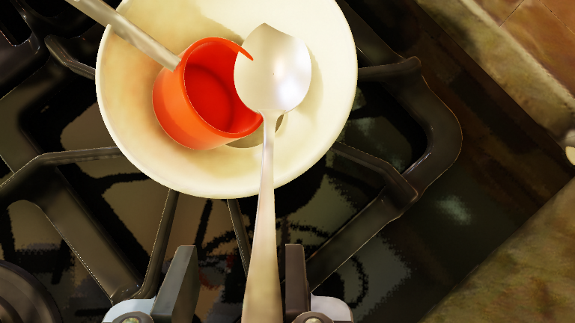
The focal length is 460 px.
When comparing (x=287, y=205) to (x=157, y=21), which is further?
(x=287, y=205)

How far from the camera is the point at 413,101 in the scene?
291mm

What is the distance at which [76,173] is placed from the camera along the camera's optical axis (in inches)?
12.52

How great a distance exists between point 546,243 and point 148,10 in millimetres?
286

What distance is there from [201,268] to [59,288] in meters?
0.096

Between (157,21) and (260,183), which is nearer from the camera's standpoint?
(260,183)

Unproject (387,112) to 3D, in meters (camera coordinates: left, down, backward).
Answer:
(-0.070, -0.034, -0.319)

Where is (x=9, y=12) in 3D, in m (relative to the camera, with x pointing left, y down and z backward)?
(0.207, -0.111, -0.339)

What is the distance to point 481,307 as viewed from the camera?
301 millimetres

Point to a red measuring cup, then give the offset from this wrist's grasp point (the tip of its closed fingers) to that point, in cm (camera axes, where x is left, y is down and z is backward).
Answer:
[213,114], offset (2.4, -6.3, -8.9)

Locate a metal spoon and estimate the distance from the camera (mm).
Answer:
(279,62), 242 mm

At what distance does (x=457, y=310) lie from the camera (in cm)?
30.1

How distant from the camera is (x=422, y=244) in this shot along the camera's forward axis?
30.4cm

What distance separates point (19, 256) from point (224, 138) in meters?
0.191

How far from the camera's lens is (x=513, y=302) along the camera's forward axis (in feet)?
0.987

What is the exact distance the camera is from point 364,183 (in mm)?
312

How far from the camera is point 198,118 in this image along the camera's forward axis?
211mm

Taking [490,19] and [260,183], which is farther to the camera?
[490,19]

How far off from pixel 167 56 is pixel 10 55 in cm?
16.3

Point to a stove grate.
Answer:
(15, 146)
